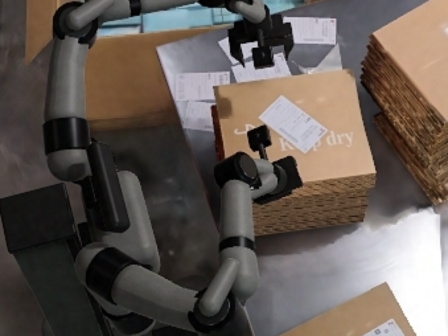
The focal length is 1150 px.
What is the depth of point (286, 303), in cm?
251.4
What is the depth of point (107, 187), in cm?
205.6
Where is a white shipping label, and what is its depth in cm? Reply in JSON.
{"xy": [300, 131], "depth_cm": 243.6}
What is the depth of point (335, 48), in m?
2.811
